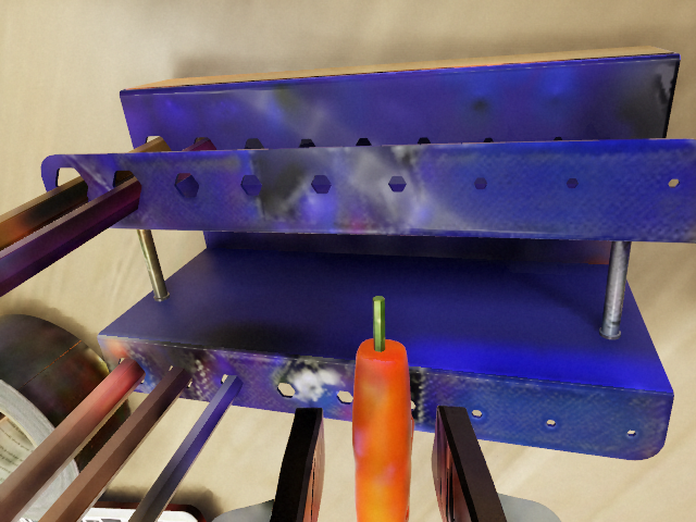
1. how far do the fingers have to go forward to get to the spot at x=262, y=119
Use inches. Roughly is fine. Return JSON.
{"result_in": 4}
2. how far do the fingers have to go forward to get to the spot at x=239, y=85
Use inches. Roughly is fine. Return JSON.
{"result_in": 4}
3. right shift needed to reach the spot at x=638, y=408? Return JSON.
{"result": true}
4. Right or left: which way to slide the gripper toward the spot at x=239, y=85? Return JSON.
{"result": "left"}
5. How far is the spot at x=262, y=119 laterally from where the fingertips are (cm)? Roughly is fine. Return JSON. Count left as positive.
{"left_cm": 4}
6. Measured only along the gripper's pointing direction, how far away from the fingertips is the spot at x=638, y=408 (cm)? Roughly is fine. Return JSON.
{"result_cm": 1}
